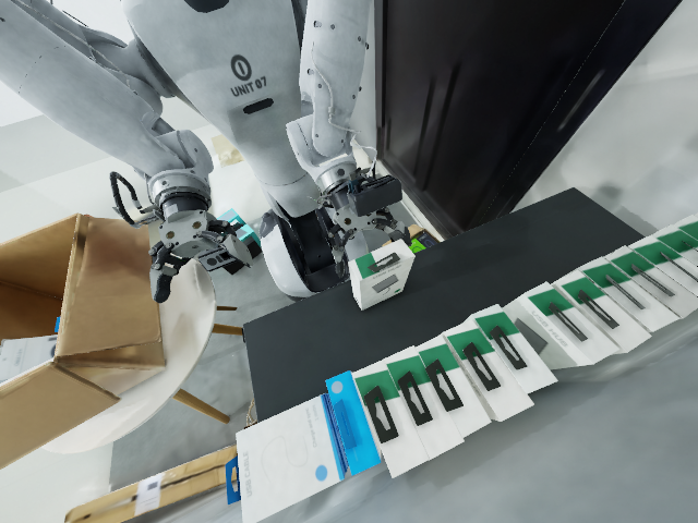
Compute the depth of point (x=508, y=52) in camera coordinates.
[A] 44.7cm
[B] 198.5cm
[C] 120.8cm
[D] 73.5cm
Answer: D
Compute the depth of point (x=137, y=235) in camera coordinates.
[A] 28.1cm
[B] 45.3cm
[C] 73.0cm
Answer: C
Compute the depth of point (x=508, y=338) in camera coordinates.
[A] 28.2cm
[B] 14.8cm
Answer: A
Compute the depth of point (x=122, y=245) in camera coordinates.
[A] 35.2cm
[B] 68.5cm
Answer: B
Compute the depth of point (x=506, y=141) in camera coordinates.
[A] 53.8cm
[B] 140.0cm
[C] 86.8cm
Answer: C
